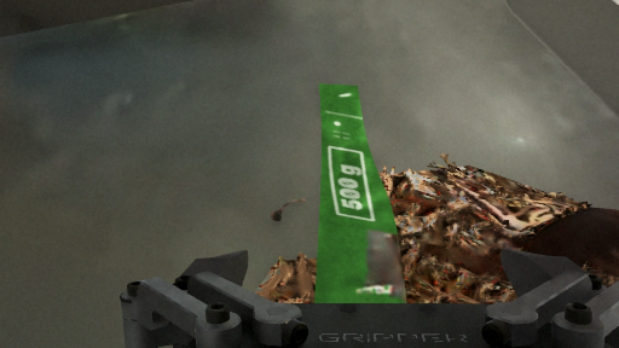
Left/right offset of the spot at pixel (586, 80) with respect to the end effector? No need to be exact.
17 centimetres right
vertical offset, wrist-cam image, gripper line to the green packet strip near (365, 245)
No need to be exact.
2 centimetres down
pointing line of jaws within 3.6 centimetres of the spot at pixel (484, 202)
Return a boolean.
False
